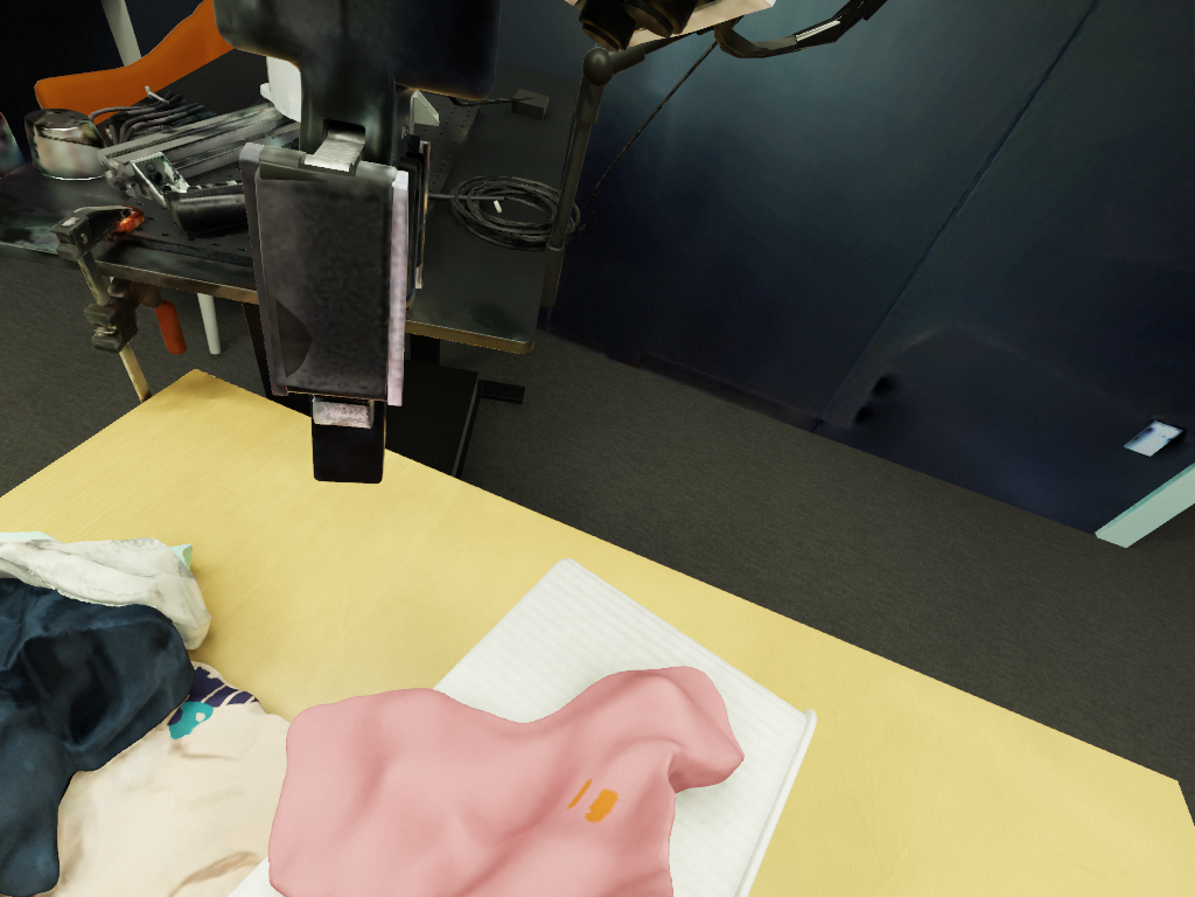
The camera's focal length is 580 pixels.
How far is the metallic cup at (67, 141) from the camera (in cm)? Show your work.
True span ≈ 8.1 cm
Edge pixels: (67, 109), (67, 181)
Apparent span = 181 - 109 = 72 px
Distance = focal length × true span / apparent span = 580 × 8.1 / 72 = 65.2 cm
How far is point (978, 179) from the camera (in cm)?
148.8
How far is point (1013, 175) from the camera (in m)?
1.46
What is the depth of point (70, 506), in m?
0.58
